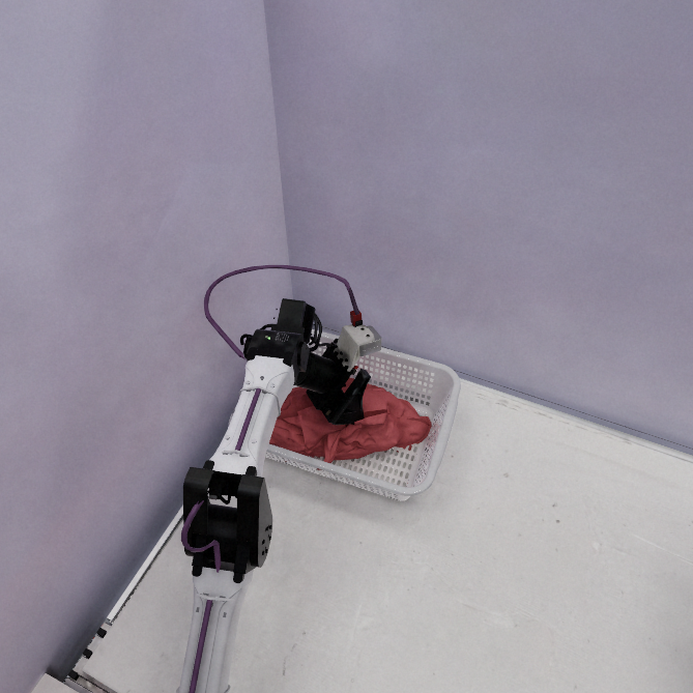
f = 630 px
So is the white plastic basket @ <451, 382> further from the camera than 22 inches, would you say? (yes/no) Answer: yes
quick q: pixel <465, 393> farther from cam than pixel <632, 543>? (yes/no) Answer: yes
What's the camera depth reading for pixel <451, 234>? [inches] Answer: 40.5 inches
